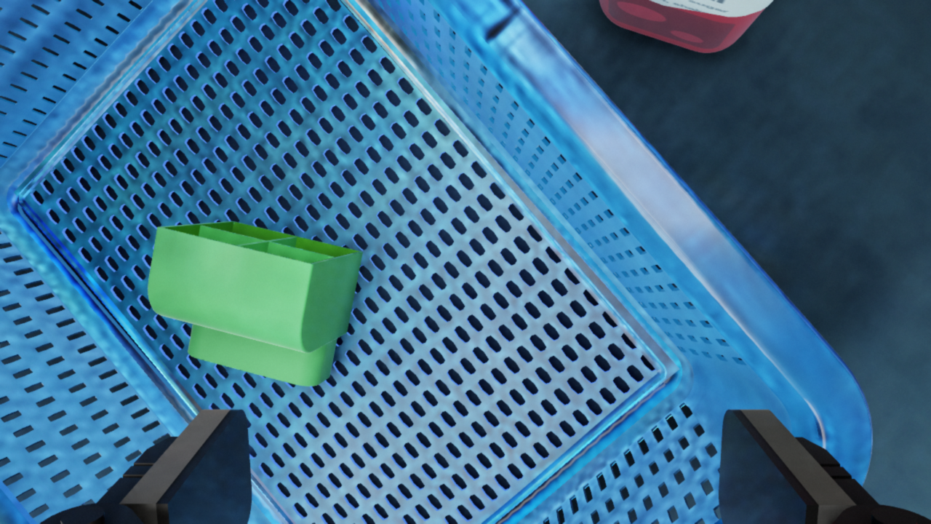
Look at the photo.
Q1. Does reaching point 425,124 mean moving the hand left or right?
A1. left

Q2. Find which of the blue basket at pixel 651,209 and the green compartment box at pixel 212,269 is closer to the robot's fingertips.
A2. the blue basket

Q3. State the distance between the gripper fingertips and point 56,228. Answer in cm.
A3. 30.6 centimetres

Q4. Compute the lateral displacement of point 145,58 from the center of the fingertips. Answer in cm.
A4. 15.2 centimetres to the left

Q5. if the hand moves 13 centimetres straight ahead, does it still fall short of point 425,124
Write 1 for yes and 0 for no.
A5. 1

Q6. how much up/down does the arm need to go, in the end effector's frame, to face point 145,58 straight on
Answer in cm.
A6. 8.0 centimetres up

